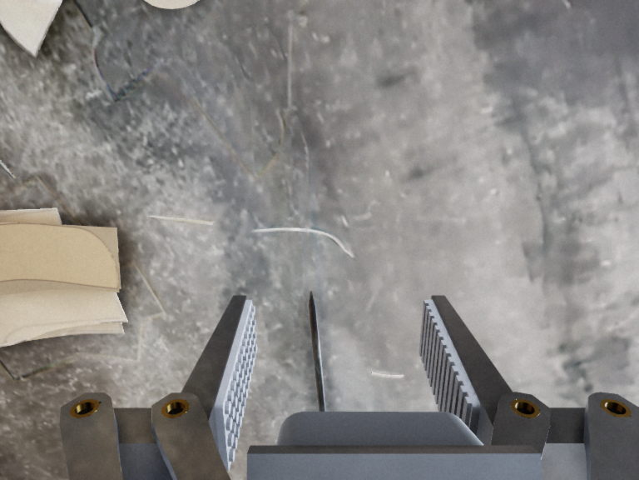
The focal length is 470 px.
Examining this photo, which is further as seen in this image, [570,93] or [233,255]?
[233,255]

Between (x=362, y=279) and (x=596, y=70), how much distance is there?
136 millimetres

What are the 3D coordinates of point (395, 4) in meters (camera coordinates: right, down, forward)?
(0.030, -0.094, 0.189)

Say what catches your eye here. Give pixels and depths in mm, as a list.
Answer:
- dark steel nail (318, 362): 250 mm

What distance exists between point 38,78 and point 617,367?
31.6cm

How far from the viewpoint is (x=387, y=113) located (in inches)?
8.08

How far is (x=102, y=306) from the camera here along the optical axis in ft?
0.773

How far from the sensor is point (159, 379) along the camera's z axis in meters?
0.263

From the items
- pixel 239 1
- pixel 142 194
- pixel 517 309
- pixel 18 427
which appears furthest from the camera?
pixel 18 427

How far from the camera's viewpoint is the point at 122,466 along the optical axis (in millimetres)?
104

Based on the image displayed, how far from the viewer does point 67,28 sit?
0.194m

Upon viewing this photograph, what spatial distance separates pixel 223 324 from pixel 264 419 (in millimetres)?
147

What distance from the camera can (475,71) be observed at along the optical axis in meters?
0.198

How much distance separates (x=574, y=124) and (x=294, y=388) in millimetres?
191

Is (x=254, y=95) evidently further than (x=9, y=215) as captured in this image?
No

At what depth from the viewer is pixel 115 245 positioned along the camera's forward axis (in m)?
0.222

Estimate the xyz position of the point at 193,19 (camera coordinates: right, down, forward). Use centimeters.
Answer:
(-5.1, -8.9, 19.2)

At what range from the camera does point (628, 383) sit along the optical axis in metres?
0.258
